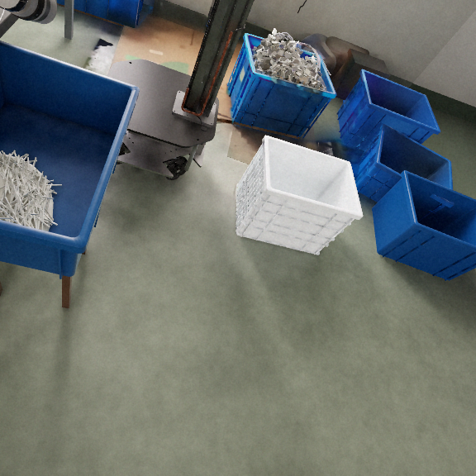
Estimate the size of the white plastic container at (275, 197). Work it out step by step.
Physical size ≈ 59.6 cm
Edge pixels: (239, 181), (359, 218)
Size in pixels = √((359 - 239)² + (218 - 181)²) = 126 px
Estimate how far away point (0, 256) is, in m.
0.81
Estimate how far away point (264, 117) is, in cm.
220.3
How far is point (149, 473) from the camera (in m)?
1.14
